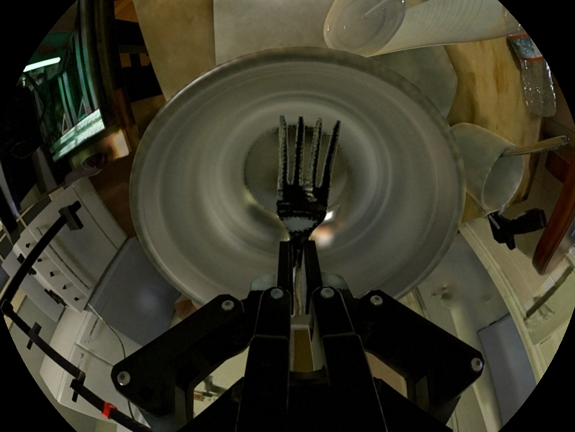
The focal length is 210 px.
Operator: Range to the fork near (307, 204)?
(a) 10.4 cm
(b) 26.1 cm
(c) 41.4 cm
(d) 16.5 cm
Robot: (a)
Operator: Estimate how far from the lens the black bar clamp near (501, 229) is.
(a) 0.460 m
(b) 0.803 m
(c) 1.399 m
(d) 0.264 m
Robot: (d)
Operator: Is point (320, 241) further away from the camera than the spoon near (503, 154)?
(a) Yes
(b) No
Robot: (a)
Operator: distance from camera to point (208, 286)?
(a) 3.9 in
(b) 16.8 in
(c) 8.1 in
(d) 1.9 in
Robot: (c)
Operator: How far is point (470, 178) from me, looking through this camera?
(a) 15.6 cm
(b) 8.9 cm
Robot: (a)
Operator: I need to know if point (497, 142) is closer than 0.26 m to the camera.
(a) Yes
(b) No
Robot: (a)
